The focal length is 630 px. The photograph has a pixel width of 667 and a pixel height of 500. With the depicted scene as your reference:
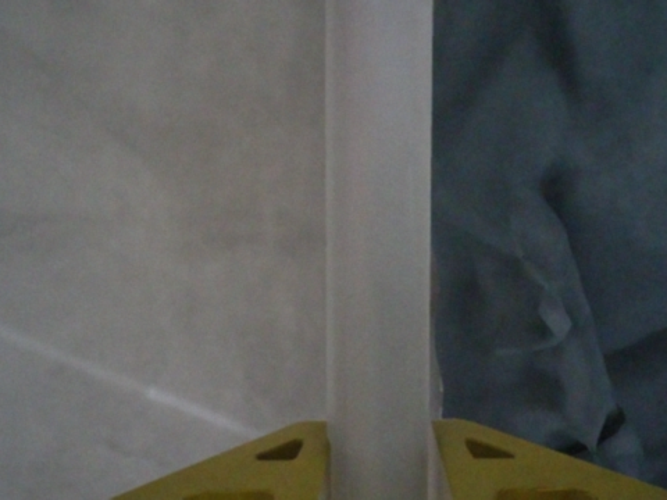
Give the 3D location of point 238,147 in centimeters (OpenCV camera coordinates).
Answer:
(-2.8, -3.1, 19.1)

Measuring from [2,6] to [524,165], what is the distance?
0.142 meters

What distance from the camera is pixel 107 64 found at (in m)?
0.178

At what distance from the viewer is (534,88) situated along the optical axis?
15.3 centimetres

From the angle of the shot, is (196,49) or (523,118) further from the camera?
(196,49)

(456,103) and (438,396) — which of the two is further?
(438,396)

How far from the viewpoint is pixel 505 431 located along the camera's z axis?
156 mm

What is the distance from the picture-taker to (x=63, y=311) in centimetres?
19.9

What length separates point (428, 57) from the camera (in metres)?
0.075

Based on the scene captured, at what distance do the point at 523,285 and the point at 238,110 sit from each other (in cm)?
9.6

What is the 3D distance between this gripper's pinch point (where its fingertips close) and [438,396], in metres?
0.099

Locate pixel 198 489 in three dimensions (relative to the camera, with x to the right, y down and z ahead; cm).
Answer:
(-1.5, 2.6, 7.0)

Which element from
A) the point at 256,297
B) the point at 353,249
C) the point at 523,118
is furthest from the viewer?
the point at 256,297

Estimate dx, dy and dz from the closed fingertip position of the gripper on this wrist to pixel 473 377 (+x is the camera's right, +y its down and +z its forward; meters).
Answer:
(0.029, 0.004, 0.071)

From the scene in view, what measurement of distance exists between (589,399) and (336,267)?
0.289ft

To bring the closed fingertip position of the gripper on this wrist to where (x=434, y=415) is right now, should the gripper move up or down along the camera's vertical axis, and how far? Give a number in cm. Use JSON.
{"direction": "down", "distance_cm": 2.1}

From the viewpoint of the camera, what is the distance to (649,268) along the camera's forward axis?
174 mm

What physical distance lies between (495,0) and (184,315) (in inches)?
5.19

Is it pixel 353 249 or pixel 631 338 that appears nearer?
pixel 353 249

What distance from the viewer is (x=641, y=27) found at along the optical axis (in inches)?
5.97

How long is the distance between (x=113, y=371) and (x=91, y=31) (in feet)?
0.343

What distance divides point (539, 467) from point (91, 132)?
0.515 ft

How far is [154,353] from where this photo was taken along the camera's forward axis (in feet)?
0.682

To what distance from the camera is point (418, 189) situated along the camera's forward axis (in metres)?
0.075

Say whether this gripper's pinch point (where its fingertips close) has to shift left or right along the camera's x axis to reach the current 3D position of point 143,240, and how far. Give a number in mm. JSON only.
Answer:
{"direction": "left", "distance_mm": 65}

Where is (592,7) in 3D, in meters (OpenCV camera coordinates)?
(0.064, -0.060, 0.152)

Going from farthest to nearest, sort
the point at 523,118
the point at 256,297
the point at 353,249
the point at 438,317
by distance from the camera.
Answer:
the point at 256,297, the point at 438,317, the point at 523,118, the point at 353,249
